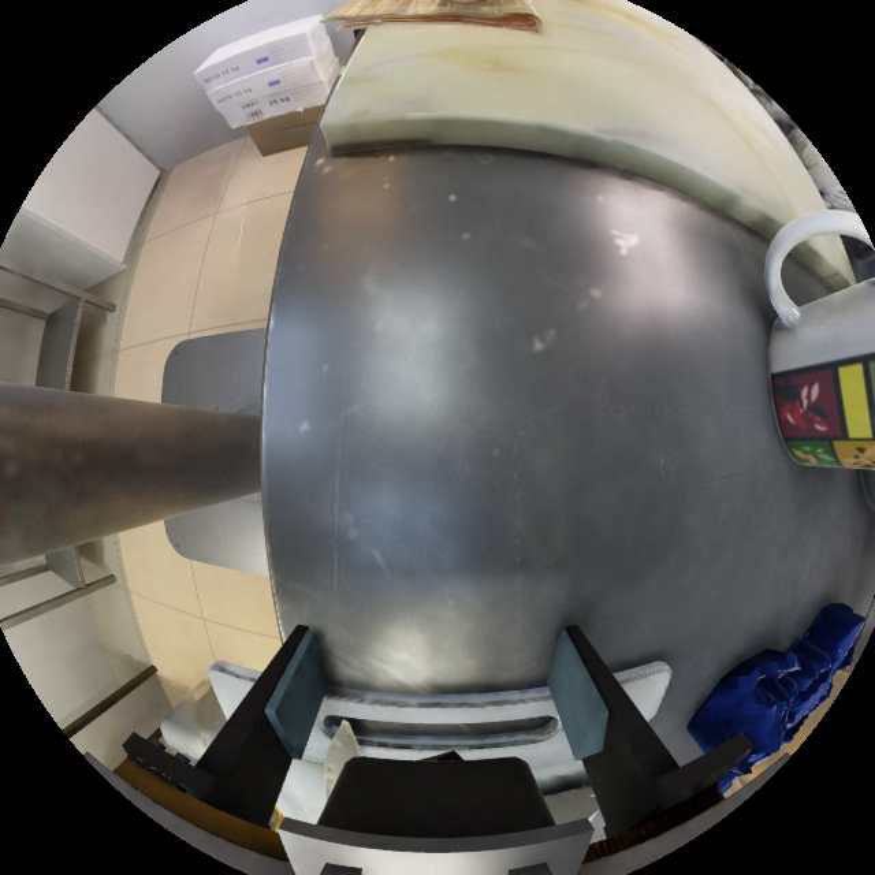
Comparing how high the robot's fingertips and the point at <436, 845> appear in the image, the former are higher.
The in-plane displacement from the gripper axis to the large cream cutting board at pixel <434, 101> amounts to 0.1 cm left and 21.1 cm up.
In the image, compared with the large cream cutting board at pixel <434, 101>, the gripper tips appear lower.
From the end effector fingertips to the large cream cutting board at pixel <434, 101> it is 21.1 cm.
